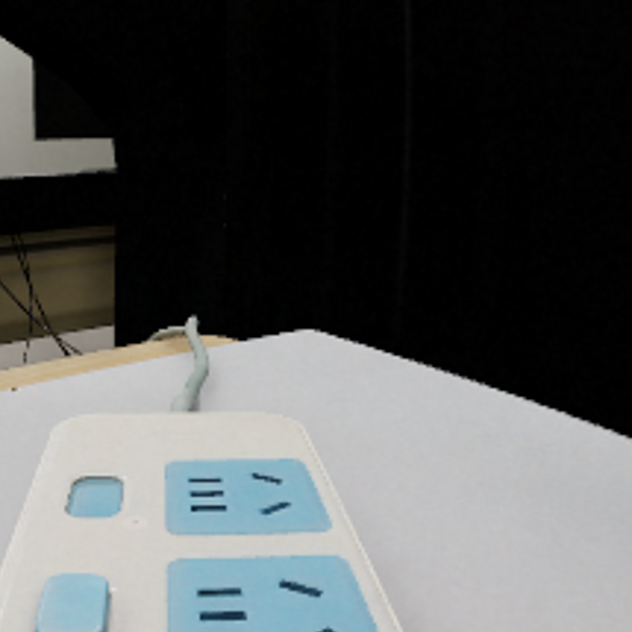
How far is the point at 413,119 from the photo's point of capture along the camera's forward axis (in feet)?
3.908

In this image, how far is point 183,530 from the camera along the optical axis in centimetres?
12.0

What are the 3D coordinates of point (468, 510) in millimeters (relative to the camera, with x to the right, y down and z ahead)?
(52, 61, 202)

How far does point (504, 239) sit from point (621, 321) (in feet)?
0.794

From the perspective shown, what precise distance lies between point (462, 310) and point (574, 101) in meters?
0.443

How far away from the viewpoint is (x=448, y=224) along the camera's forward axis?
3.952 ft

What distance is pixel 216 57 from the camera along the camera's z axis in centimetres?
135.1

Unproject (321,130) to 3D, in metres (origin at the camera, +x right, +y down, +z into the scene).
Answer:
(0.024, -0.401, 1.376)

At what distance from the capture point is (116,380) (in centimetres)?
29.4

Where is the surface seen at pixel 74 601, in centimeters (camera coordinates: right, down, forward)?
(-3.7, 4.5, 8.9)

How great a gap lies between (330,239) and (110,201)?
576 mm

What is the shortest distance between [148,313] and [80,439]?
141.9 cm

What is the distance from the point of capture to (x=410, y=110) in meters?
1.201

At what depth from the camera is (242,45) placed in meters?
1.187

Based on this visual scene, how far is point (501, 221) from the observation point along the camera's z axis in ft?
3.596

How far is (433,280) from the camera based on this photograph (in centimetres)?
123.0
